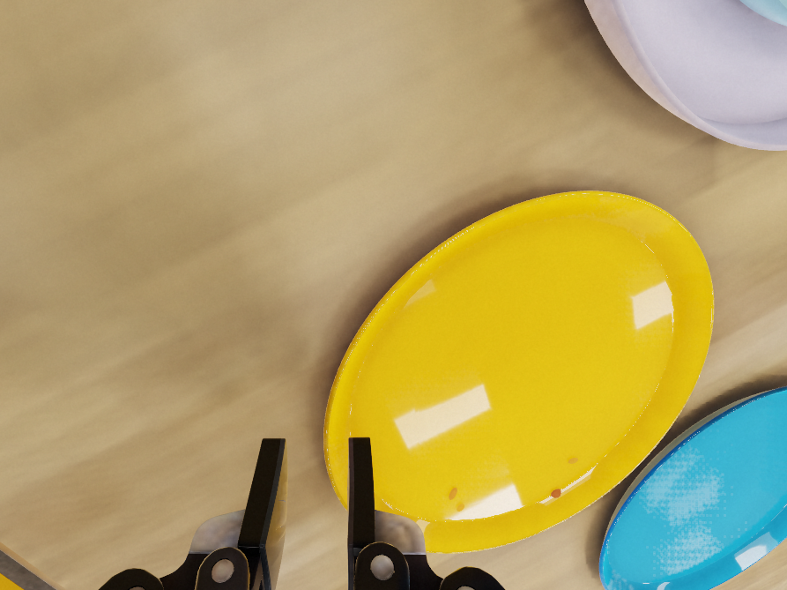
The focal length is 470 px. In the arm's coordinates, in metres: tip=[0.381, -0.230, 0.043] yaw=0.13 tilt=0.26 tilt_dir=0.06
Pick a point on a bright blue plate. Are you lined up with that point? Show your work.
Bright blue plate: at (693, 530)
Going straight down, the gripper lands at: (300, 396)
Offset right in the image ~ 0.246 m
Offset up in the image ~ -0.151 m
Image right, in the arm's axes = (cos(yaw), sin(yaw)) = (cos(0.13), sin(0.13)) = (0.992, 0.130)
Image up, in the arm's axes = (-sin(yaw), cos(yaw)) = (-0.130, 0.992)
Move = offset right * image right + offset up * image up = 0.246 * (0.992, 0.130) + (-0.151) * (-0.130, 0.992) = (0.264, -0.118) m
Goal = tip + move = (0.381, -0.230) + (0.264, -0.118) = (0.645, -0.348) m
Distance to move = sqrt(0.264**2 + (-0.118)**2) = 0.289 m
Lined up (within 0.02 m)? 0.289 >= 0.02, so no
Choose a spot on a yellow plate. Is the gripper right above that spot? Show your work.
Yellow plate: at (538, 378)
Going straight down, the gripper lands at: (300, 396)
Offset right in the image ~ 0.102 m
Offset up in the image ~ -0.007 m (measured in the arm's xy plane; from this camera angle, the point appears above the landing spot)
Image right, in the arm's axes = (cos(yaw), sin(yaw)) = (cos(0.13), sin(0.13)) = (0.992, 0.130)
Image up, in the arm's axes = (-sin(yaw), cos(yaw)) = (-0.130, 0.992)
Move = offset right * image right + offset up * image up = 0.102 * (0.992, 0.130) + (-0.007) * (-0.130, 0.992) = (0.102, 0.006) m
Goal = tip + move = (0.381, -0.230) + (0.102, 0.006) = (0.483, -0.224) m
Distance to move = sqrt(0.102**2 + 0.006**2) = 0.102 m
Lined up (within 0.02 m)? 0.102 >= 0.02, so no
